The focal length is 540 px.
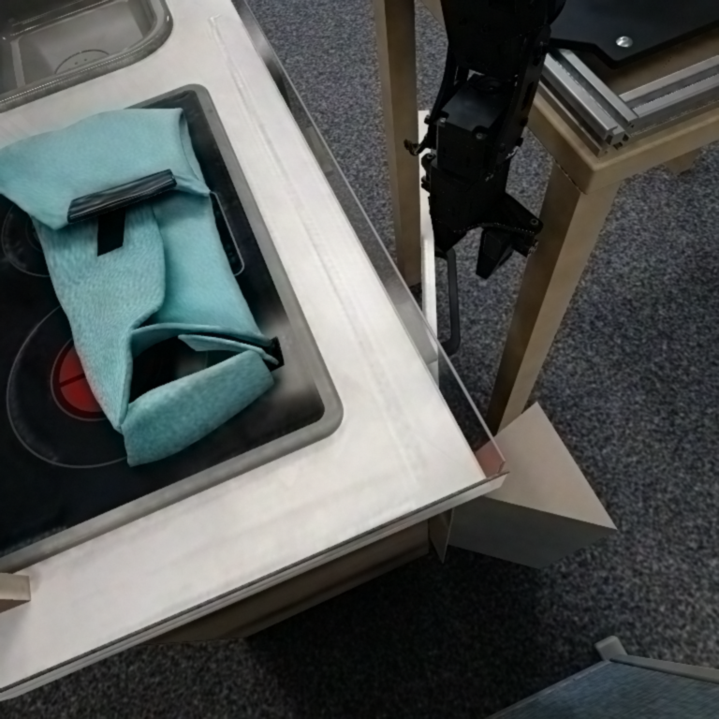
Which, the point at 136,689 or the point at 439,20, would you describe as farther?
the point at 136,689

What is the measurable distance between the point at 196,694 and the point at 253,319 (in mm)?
621

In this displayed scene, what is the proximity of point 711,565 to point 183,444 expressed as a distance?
0.711 m

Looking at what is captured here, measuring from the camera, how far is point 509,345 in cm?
54.6

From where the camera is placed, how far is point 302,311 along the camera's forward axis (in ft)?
0.929

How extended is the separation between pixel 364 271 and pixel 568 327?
25.24 inches

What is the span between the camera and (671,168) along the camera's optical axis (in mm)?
948

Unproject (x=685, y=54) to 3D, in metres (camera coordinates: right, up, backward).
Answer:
(0.201, 0.188, -0.332)

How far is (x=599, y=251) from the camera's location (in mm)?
898

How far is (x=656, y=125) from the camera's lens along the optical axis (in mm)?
301

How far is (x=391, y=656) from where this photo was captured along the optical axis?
0.675 m

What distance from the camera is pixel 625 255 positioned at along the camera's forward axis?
2.915ft

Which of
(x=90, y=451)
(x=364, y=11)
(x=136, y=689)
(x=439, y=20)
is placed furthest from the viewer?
(x=364, y=11)

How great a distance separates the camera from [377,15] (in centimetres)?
52.0

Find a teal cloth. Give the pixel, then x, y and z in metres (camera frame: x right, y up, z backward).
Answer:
(149, 259), at (-0.112, 0.053, -0.286)

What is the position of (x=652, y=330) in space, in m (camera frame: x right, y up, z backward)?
(0.450, 0.045, -0.825)

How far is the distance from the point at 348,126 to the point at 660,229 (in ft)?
2.025

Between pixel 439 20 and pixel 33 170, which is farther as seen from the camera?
pixel 439 20
